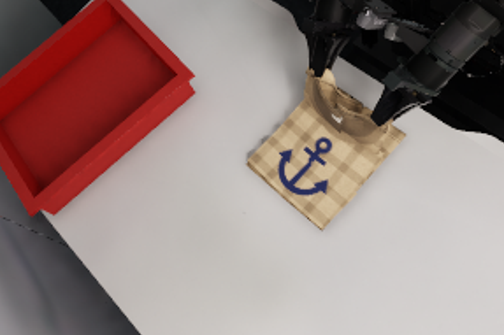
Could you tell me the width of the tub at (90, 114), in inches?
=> 14.9
